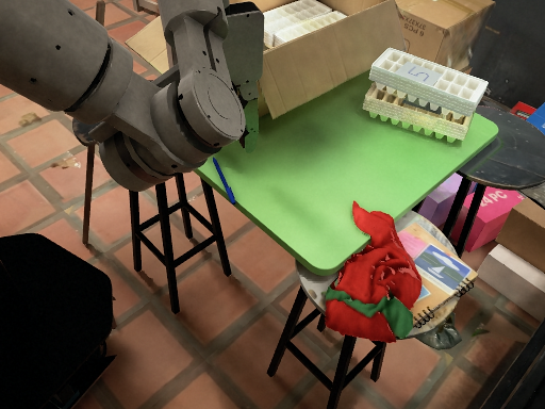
In this photo, of the spiral notebook at (440, 284) and the dark brown stick at (87, 187), the more distant one is the dark brown stick.
The z-distance from the camera to point (227, 172) is 101.1cm.
In this photo, of the round stool at (311, 281) and the white ice tray at (463, 90), the one closer to the camera is the round stool.
